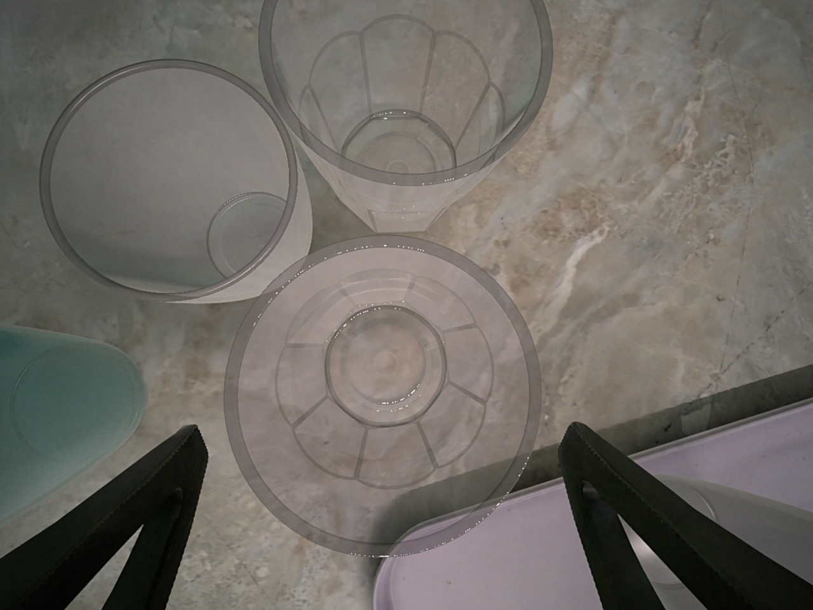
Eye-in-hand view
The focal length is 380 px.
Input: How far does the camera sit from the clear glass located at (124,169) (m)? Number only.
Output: 0.134
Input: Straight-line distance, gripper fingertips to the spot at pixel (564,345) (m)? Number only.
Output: 0.128
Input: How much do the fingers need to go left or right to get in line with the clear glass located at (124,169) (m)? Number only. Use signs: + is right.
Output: -0.093
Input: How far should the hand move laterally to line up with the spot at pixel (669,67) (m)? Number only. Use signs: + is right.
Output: 0.159
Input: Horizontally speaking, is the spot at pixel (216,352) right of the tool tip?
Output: Nope
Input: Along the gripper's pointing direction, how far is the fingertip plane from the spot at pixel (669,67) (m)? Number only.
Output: 0.176
